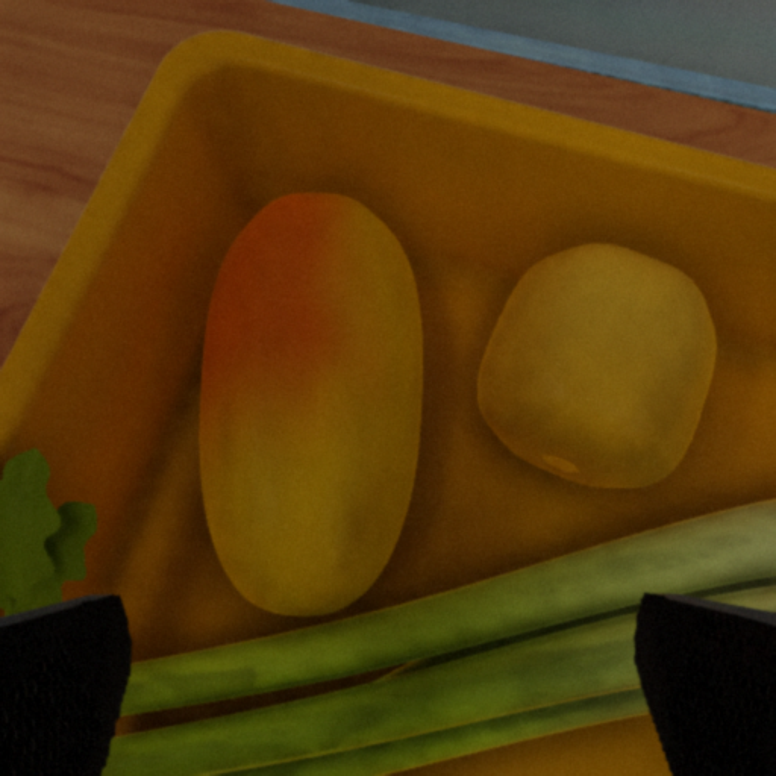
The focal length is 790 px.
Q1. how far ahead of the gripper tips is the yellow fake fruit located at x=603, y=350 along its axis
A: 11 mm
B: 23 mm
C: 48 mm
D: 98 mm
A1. D

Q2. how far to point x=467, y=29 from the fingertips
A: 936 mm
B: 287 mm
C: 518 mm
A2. B

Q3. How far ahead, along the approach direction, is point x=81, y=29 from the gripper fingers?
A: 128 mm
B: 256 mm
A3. B

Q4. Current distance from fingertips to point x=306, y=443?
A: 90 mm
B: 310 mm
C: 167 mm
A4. A

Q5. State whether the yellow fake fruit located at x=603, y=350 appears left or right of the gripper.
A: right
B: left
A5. A

